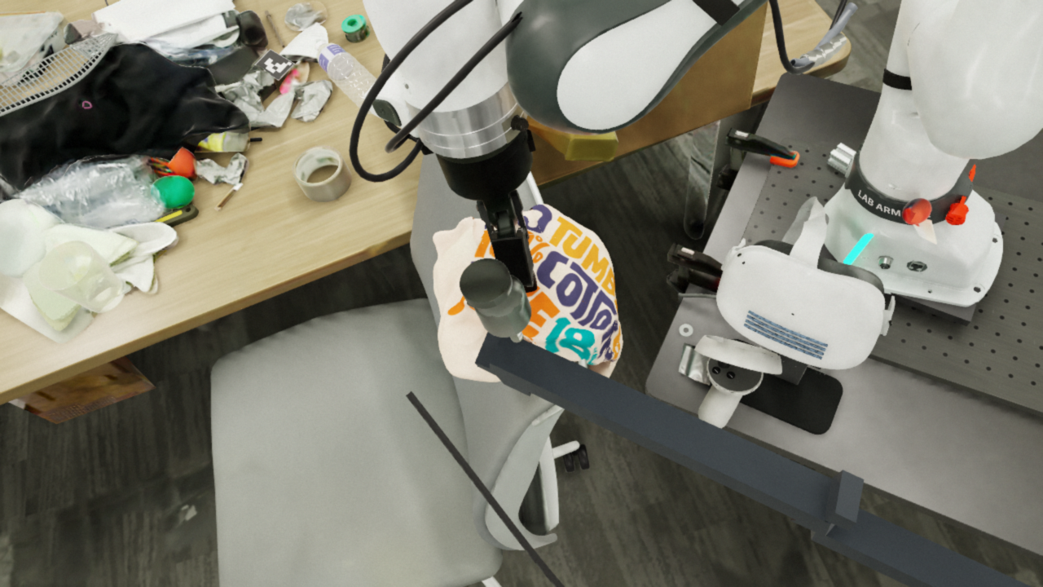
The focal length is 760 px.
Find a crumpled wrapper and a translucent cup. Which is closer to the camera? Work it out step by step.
Crumpled wrapper: at (217, 171), depth: about 132.7 cm
Translucent cup: at (106, 294), depth: about 120.5 cm
Depths: 120.5 < 132.7
Answer: translucent cup
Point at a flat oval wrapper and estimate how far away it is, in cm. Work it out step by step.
Position in the image: (318, 15)
Edges: (285, 22), (325, 8)
Size in pixels = sqrt((325 - 285)^2 + (22 - 8)^2) = 42 px
Actual size: about 8.5 cm
Depth = focal length * actual size / size in pixels = 760 * 8.5 / 42 = 153.8 cm
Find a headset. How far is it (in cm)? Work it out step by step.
Position in the image: (773, 314)
Edges: (757, 241), (854, 366)
Size in pixels = sqrt((854 - 757)^2 + (366 - 241)^2) = 158 px
Actual size: about 18.1 cm
Depth = focal length * actual size / size in pixels = 760 * 18.1 / 158 = 87.1 cm
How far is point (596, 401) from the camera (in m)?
0.503
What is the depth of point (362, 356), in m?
1.318
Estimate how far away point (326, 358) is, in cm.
131.3
